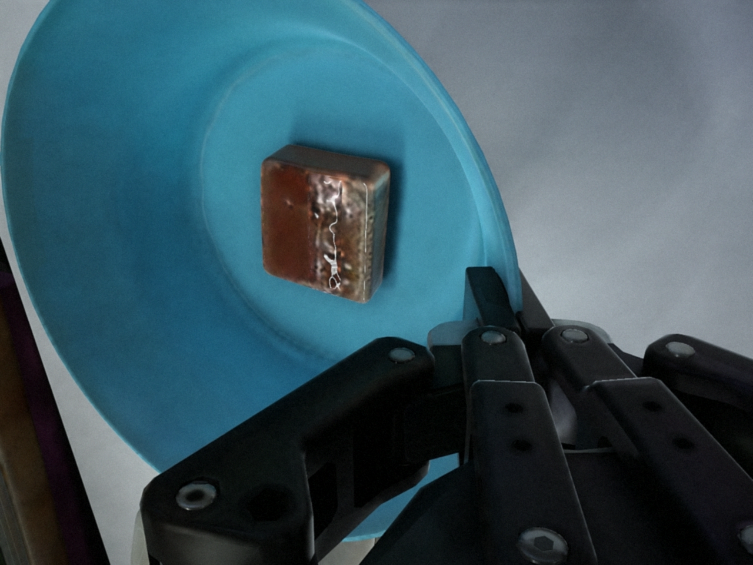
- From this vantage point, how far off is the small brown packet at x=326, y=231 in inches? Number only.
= 8.6
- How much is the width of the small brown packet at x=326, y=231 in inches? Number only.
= 1.7
